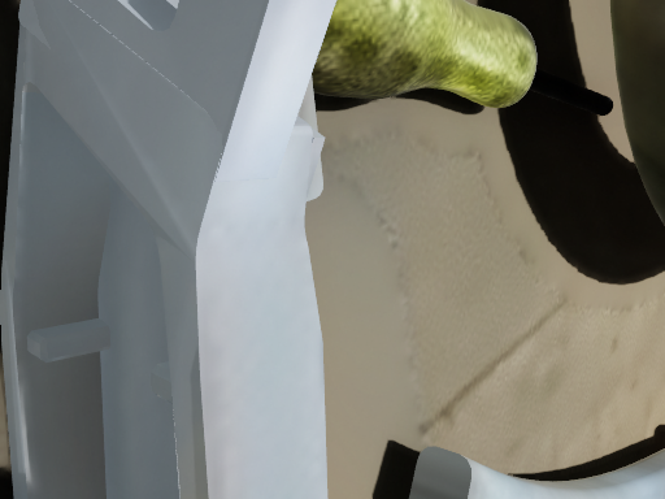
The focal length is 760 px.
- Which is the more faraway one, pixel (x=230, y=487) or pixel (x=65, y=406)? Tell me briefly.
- Pixel (x=65, y=406) lies farther out.
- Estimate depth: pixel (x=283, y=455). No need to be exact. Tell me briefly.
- Estimated at 9 centimeters.
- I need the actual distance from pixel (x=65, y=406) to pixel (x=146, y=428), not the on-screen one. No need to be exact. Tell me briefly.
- 2 centimeters
